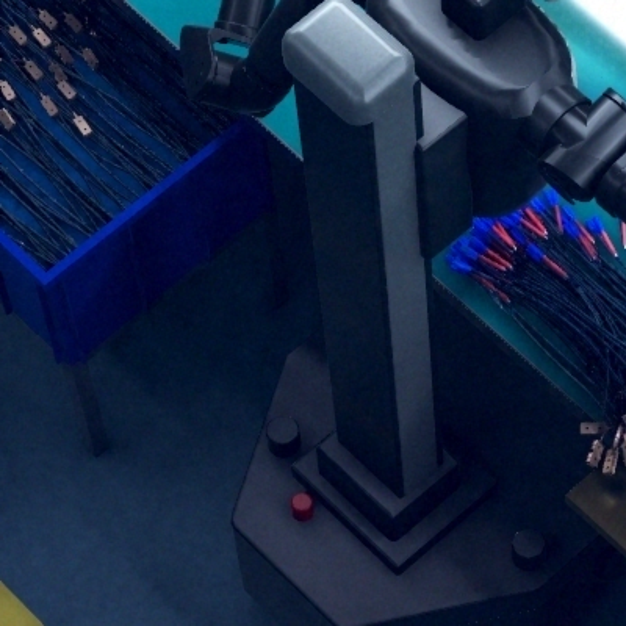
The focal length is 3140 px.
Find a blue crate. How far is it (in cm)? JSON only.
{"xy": [119, 284], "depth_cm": 494.7}
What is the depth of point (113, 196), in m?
4.92
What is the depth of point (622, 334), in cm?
449.5
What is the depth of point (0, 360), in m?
5.38
